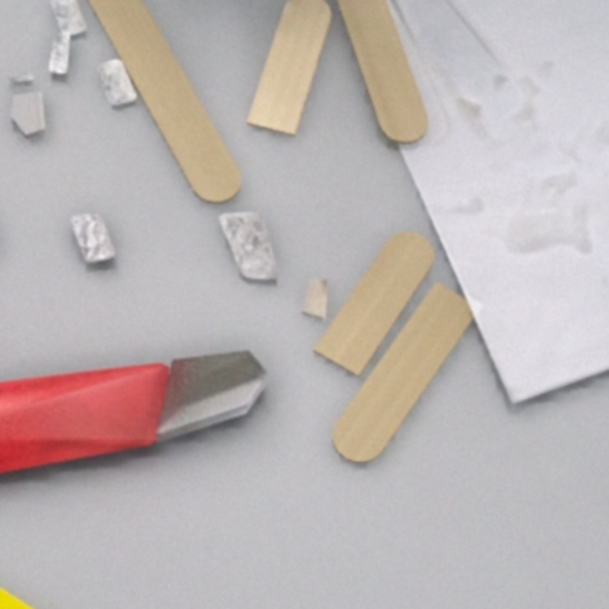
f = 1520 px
depth to the white paper sheet at pixel 561,256: 56.3 cm
distance from camera to the spot at pixel 433,301: 55.4 cm
the spot at pixel 140,414 depth (from camera): 52.0 cm
the spot at pixel 312,312–the white paper sheet at pixel 561,256 distance: 9.6 cm
the spot at pixel 146,19 distance to camera: 60.2 cm
the spot at pixel 190,183 depth (from camera): 57.0 cm
the spot at pixel 17,123 camera range: 57.6 cm
